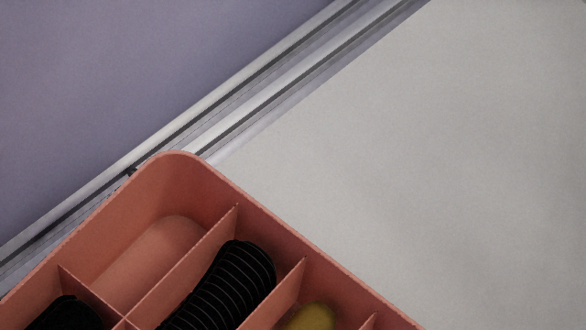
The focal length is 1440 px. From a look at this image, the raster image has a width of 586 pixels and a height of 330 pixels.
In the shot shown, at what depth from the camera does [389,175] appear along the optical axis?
1.078 m

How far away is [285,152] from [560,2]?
10.70 inches

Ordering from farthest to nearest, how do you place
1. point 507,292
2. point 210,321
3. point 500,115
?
point 500,115
point 507,292
point 210,321

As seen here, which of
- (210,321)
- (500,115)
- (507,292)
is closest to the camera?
(210,321)

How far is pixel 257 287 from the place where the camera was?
96.9 cm

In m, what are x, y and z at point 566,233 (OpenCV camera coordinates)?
(0.202, 0.050, 1.066)

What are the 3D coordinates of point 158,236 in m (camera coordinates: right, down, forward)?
(-0.096, 0.051, 1.033)

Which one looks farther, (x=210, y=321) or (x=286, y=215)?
(x=286, y=215)

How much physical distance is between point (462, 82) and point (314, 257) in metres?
0.242

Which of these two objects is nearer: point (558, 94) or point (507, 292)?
point (507, 292)

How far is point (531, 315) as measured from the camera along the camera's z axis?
3.378ft

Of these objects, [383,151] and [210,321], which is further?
[383,151]

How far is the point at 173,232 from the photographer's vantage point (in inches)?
40.76

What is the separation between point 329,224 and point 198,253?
0.403 ft

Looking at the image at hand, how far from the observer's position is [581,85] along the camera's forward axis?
1134mm

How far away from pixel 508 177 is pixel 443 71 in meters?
0.103

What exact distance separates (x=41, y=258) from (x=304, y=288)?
19.3cm

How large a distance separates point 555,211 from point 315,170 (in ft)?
0.594

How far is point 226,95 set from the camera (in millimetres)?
1158

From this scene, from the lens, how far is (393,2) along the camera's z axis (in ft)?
3.865

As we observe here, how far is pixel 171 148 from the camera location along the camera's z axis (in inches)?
44.33

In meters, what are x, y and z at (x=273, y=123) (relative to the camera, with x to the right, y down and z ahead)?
(-0.015, -0.032, 1.093)

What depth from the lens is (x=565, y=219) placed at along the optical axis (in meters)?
1.072
